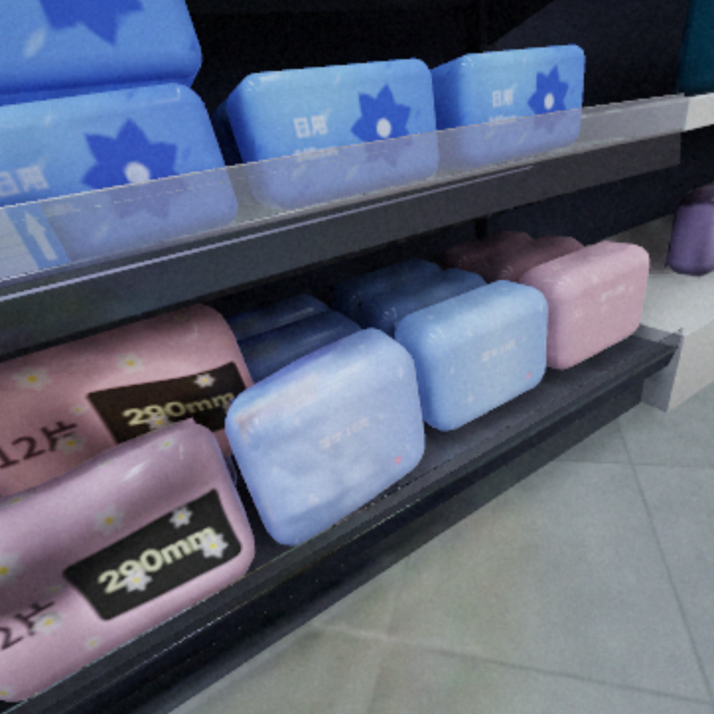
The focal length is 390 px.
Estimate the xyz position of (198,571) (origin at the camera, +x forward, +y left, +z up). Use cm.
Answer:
(33.8, 13.0, -18.3)

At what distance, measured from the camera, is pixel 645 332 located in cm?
60.1

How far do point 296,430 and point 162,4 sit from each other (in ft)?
0.992

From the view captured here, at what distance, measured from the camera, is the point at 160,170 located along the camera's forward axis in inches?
11.68

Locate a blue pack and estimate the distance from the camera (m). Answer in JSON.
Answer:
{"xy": [373, 109], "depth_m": 0.342}

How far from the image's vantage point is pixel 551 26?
0.784 m

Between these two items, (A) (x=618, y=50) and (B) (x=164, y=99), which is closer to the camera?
(B) (x=164, y=99)

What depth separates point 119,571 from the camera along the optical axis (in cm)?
31.2

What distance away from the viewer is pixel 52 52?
26.5 centimetres

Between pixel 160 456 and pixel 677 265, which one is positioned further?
pixel 677 265

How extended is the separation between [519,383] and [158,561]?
416mm

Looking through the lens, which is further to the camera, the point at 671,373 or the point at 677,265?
the point at 677,265

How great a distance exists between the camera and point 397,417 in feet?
1.308

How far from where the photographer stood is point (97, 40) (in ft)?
0.889

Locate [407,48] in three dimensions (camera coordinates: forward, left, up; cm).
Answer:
(69.0, -9.2, 51.1)

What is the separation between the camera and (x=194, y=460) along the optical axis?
31.2 centimetres

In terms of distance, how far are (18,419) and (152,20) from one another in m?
0.302

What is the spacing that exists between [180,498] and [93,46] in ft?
0.982
